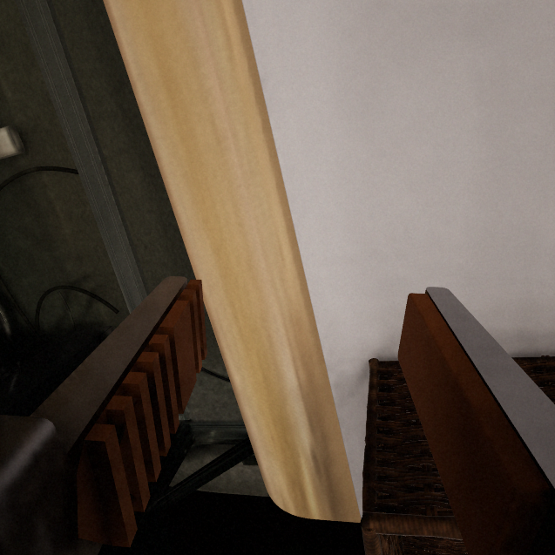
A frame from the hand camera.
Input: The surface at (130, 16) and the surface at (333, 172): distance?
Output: approximately 0.160 m
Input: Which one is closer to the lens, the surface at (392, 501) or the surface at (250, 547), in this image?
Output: the surface at (392, 501)
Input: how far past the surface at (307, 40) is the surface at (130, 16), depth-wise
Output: approximately 0.032 m
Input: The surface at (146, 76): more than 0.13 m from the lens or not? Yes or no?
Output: yes
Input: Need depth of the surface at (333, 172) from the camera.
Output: approximately 0.228 m
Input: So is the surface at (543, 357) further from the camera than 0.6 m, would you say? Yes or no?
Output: no
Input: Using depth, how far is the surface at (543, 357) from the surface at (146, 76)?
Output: approximately 0.308 m
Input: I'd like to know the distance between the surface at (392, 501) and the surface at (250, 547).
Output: approximately 1.280 m
